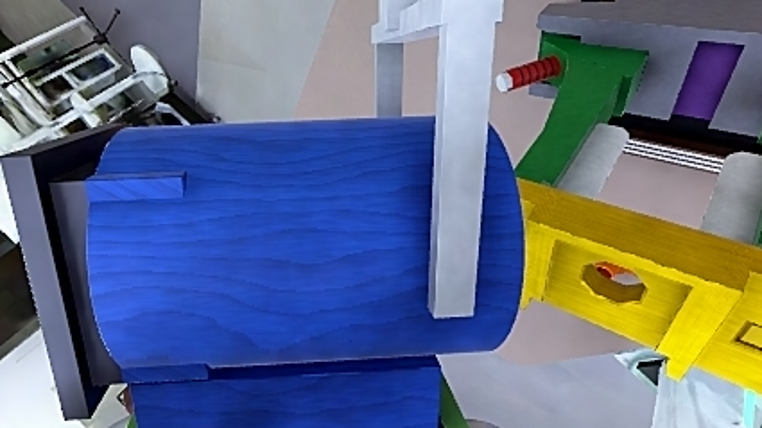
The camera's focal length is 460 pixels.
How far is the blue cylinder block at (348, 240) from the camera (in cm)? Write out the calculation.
Real span ≈ 10.1 cm
Opposite edges: (39, 318), (519, 198)
Apparent span = √((519 - 39)² + (318 - 198)²) = 495 px
Depth = focal length × real span / apparent span = 460 × 10.1 / 495 = 9.4 cm
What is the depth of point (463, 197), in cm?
8.2
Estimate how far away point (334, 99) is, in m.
0.692
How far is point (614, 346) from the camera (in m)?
0.645
